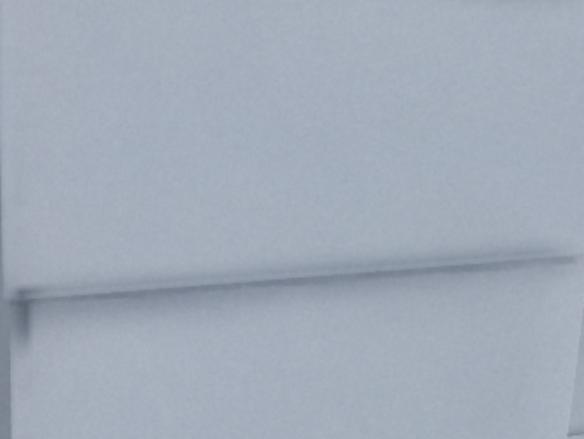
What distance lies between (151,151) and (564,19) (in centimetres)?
6.4

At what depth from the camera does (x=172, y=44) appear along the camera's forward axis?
119 mm

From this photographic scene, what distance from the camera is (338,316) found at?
144 mm

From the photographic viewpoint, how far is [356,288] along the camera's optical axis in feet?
0.472

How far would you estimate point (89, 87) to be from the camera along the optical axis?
0.116 metres

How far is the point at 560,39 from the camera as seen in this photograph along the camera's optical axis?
0.475ft

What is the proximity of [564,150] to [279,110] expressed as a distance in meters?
0.047

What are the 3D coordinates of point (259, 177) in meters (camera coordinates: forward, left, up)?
(0.129, 0.005, 0.006)

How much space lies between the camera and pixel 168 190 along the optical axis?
0.124m

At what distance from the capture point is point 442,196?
0.468ft

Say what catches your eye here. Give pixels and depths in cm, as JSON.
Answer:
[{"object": "white box", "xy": [137, 146], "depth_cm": 12.0}]

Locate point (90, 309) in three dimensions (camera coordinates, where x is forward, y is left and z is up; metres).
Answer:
(0.126, 0.027, -0.012)

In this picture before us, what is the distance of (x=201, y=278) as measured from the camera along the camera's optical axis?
129 millimetres

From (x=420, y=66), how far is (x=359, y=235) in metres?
0.025
